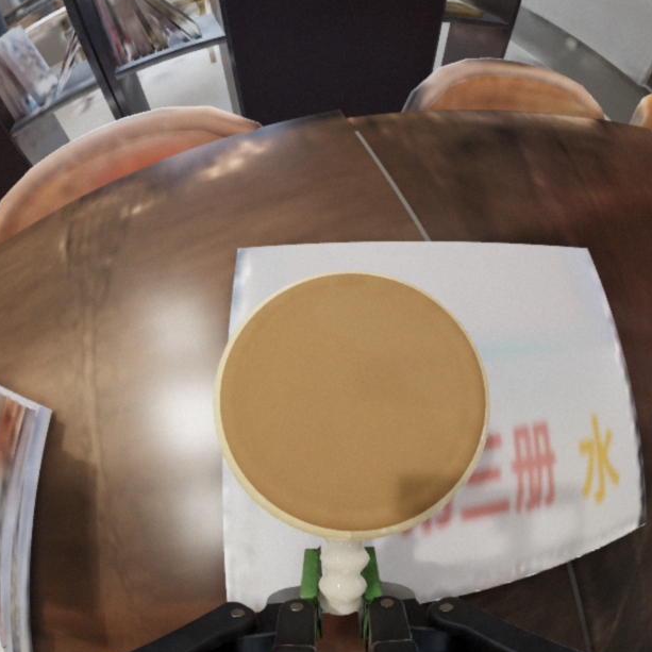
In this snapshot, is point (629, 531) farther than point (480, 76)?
No

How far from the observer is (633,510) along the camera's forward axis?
155mm

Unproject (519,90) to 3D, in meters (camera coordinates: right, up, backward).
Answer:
(0.318, 0.387, -0.417)

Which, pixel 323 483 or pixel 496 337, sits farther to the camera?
pixel 496 337

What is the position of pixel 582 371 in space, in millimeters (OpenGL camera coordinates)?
(182, -33, -198)

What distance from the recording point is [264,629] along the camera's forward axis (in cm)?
7.9

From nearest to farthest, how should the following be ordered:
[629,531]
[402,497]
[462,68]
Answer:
1. [402,497]
2. [629,531]
3. [462,68]

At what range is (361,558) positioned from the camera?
94mm

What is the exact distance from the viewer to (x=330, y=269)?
0.755ft

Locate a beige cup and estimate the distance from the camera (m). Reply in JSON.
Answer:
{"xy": [303, 428], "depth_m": 0.098}

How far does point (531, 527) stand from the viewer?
0.160 m

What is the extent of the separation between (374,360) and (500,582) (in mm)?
171

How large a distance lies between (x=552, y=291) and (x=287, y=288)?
21.2 centimetres

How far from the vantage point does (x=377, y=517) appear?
0.282 ft

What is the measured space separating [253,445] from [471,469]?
0.066 meters

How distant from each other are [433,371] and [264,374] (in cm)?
5.3

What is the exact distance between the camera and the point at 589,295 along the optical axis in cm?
22.2

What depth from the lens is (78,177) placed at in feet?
1.118
